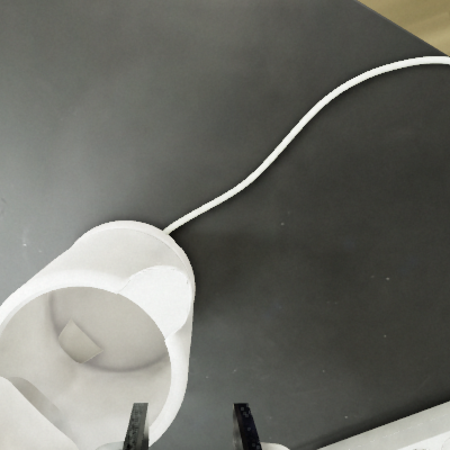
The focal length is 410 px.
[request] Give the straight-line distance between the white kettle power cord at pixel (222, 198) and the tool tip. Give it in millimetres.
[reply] 239 millimetres
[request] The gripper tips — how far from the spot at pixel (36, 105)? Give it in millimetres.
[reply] 323 millimetres
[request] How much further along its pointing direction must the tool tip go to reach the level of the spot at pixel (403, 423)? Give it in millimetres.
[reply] 214 millimetres
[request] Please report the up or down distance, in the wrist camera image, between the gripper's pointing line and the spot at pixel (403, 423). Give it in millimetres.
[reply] down 131 millimetres
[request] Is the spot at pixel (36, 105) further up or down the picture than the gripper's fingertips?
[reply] up
